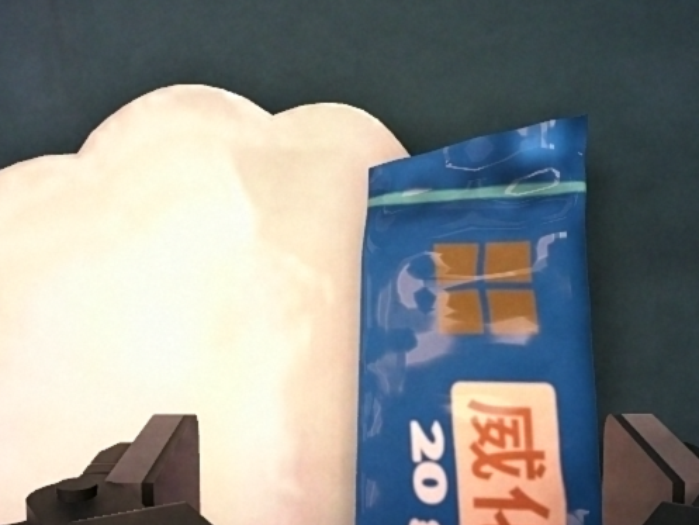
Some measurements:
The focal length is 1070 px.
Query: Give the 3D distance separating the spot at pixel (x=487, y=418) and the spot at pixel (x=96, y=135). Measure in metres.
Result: Straight line: 0.111 m.
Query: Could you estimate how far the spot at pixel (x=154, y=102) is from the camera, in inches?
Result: Close to 10.0 in.
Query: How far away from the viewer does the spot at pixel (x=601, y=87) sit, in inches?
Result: Maybe 10.7 in.
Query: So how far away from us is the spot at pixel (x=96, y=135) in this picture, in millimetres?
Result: Depth: 252 mm.
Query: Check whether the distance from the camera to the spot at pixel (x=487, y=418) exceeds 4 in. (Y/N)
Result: Y
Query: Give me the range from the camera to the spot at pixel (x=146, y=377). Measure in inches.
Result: It's roughly 9.8 in from the lens.
